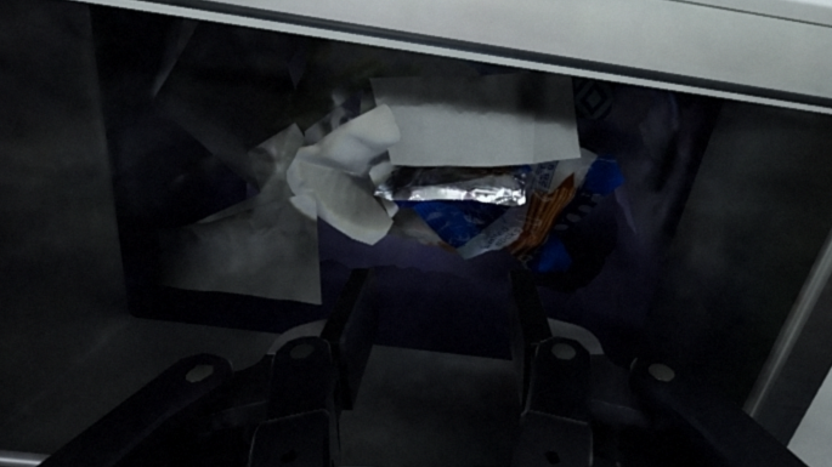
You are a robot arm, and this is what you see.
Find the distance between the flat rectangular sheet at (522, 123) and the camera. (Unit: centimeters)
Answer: The depth is 25.0 centimeters.
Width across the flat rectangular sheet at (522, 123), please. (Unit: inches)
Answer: Just about 2.0 inches.
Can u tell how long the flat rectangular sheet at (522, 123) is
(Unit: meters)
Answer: It's about 0.106 meters long.
